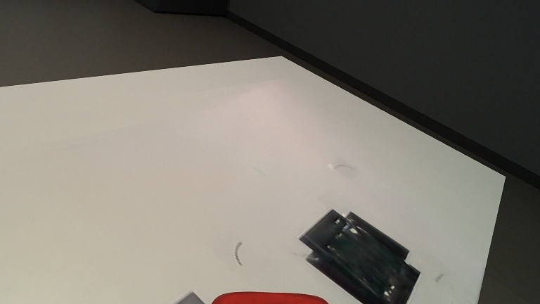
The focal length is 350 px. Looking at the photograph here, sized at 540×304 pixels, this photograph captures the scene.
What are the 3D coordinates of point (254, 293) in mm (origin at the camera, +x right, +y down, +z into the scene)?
(-9, 87, 215)

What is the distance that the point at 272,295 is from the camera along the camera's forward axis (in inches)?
8.44

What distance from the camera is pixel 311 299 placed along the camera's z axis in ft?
0.695

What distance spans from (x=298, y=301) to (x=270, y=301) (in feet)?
0.055

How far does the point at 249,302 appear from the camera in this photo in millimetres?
210

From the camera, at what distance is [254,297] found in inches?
8.38

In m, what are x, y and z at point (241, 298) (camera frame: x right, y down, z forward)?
(-0.017, 0.088, 0.212)

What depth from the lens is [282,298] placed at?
212mm

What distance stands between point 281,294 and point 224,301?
0.035 meters

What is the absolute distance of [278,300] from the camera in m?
0.211

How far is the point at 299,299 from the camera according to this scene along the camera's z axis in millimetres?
212

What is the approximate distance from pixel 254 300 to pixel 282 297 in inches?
0.66

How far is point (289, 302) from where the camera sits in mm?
210

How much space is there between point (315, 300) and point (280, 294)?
0.021m

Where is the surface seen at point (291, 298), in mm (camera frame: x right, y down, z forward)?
(13, 88, 212)

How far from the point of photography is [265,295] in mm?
214
